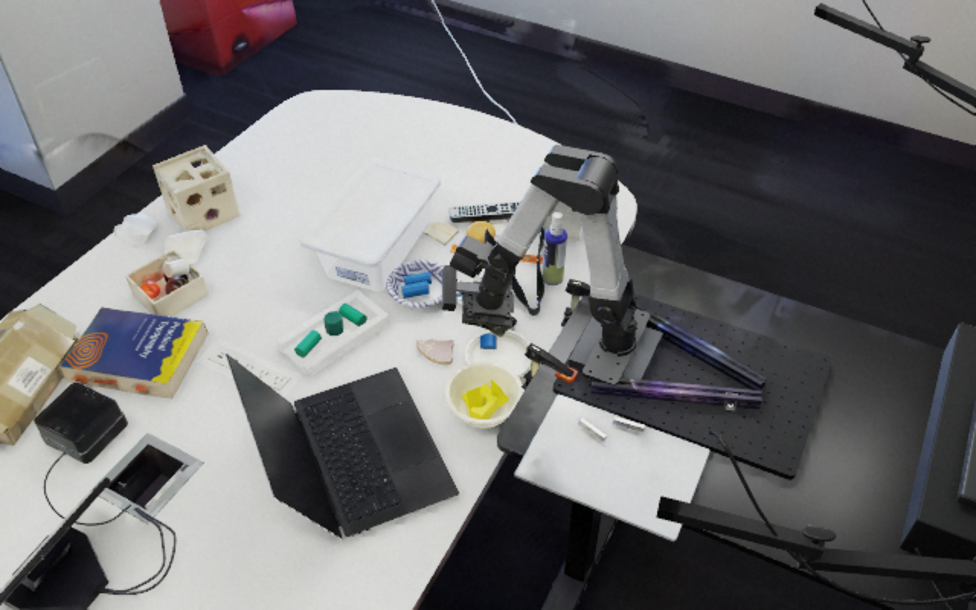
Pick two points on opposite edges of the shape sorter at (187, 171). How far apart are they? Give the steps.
Actual size ~ 12.6 cm
Edge pixels: (164, 181), (213, 160)
Apparent size = sqrt((213 - 164)**2 + (181 - 160)**2) = 53 px
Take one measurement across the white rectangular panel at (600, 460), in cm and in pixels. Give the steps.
Actual size ~ 29.0 cm
Edge pixels: (535, 435), (692, 495)
Apparent size = sqrt((692 - 535)**2 + (495 - 435)**2) = 168 px
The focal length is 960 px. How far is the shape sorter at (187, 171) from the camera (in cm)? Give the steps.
Depth = focal length * actual size / apparent size = 960 * 12.6 / 53 = 228.2 cm
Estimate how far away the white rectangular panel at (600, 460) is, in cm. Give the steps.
Depth = focal length * actual size / apparent size = 960 * 29.0 / 168 = 165.7 cm
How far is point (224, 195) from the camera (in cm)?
230.9
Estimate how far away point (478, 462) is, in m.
1.866
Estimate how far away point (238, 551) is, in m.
1.735
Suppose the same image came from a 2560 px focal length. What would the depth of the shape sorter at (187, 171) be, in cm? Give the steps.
Depth = focal length * actual size / apparent size = 2560 * 12.6 / 53 = 608.6 cm
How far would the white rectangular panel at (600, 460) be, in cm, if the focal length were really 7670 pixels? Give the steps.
Depth = focal length * actual size / apparent size = 7670 * 29.0 / 168 = 1324.0 cm
